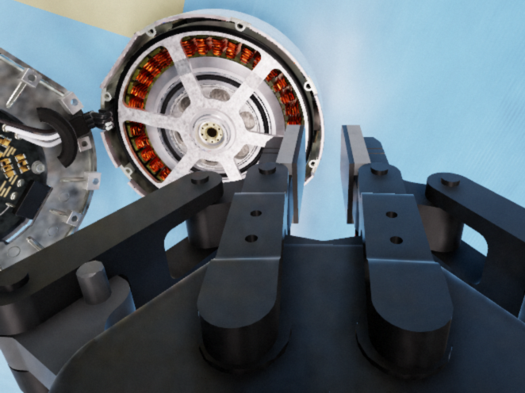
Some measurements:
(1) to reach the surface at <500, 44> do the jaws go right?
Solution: yep
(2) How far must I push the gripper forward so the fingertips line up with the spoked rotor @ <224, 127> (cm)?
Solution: Around 1.6 centimetres to go.
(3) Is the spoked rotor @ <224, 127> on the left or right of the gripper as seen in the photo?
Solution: Easy: left.
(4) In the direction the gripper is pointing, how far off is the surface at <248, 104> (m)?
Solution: About 0.023 metres.
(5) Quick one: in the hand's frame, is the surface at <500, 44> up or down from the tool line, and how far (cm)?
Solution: The TCP, moving up or down in the end effector's frame to center on the surface at <500, 44>, needs to go 3.3 centimetres up.
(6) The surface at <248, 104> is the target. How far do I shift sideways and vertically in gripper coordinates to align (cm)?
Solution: The gripper should go 3.2 centimetres left and 1.2 centimetres up.
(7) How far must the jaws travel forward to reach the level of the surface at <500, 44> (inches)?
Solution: It's 2.1 inches.
